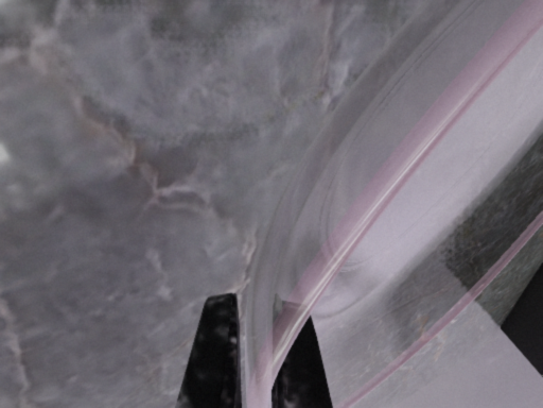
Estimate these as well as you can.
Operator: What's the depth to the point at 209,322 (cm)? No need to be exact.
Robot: ~9 cm
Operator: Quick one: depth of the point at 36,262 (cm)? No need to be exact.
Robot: ~14 cm
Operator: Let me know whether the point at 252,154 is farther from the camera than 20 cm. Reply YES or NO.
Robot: NO
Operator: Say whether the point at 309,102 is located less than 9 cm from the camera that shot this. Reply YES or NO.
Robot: NO
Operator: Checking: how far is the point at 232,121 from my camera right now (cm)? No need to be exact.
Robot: ~14 cm
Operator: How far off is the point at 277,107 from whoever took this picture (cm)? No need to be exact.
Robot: ~14 cm
